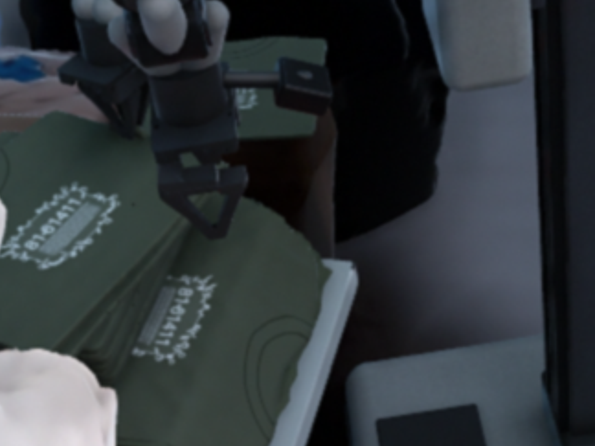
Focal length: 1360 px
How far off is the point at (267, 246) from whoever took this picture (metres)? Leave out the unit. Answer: 1.37
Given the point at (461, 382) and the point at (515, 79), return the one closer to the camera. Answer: point at (515, 79)
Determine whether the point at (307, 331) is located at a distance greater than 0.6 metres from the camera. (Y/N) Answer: Y
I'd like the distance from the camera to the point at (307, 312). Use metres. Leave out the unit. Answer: 1.38
